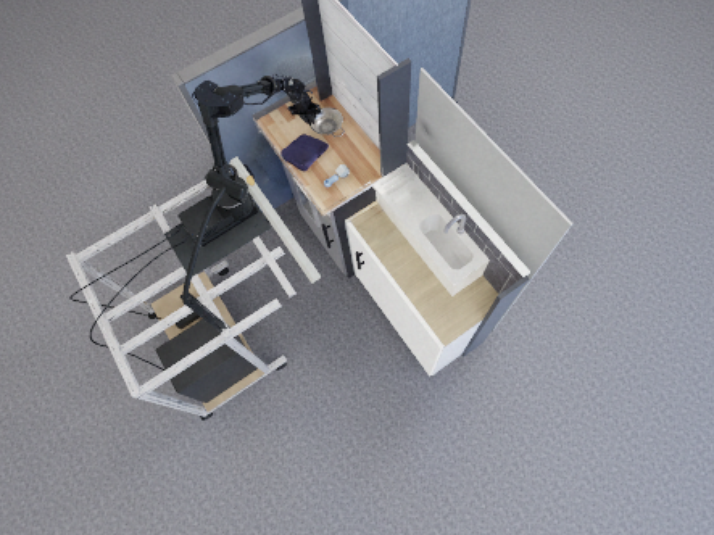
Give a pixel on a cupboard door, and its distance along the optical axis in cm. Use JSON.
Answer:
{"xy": [421, 340], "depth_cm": 158.7}

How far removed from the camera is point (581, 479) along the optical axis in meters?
1.72

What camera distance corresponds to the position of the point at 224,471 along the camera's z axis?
179.9 cm

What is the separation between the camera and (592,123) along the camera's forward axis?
2.19 metres

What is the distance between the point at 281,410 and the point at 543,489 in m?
0.91

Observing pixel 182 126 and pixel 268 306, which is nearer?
pixel 268 306

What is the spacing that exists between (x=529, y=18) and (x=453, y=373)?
5.695ft

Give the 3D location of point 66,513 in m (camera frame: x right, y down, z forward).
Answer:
(-0.961, 0.809, 1.784)

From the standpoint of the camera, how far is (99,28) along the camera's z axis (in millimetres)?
2561

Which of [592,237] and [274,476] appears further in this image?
[592,237]

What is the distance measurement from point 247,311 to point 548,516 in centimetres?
123.4

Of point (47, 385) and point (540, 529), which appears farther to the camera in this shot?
point (47, 385)

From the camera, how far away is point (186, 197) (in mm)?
1516

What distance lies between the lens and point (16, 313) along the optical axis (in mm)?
2045

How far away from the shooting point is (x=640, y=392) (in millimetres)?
1802

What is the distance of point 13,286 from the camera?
6.847 feet

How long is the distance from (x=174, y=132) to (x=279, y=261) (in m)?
0.81

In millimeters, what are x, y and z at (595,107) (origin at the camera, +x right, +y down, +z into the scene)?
(1043, -704, 2219)
